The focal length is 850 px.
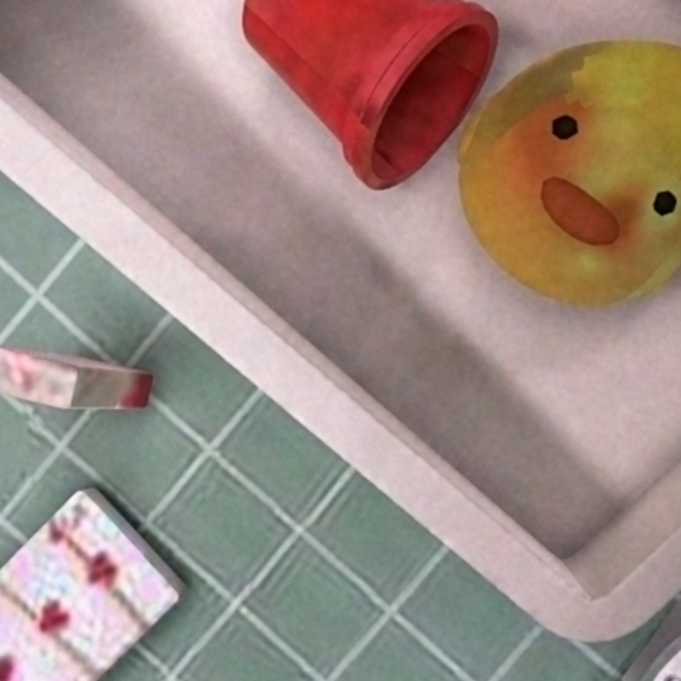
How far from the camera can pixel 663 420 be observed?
13.4 centimetres

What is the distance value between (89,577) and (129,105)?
0.231 metres

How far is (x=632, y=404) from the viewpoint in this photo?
0.442ft

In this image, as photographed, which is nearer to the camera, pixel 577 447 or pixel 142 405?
pixel 577 447

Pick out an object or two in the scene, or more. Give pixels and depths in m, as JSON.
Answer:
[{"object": "yellow duck toy", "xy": [637, 145], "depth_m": 0.103}, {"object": "red cup", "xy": [399, 82], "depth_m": 0.116}]

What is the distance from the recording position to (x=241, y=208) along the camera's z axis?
14.6 centimetres

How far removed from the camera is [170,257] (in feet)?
0.336

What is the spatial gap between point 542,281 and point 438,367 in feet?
0.090

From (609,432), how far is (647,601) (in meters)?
0.035

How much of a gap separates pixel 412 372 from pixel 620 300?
36 millimetres

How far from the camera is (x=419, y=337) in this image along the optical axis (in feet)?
0.459

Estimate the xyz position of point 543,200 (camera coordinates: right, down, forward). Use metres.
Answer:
(0.025, -0.017, 0.106)

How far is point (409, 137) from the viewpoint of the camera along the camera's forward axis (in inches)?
5.56

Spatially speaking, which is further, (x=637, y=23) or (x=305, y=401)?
(x=637, y=23)

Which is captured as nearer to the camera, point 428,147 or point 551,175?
point 551,175

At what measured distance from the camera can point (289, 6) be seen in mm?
125

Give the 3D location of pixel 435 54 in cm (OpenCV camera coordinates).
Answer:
(1.5, -4.5, 13.8)

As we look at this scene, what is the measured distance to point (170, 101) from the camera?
14.9 cm
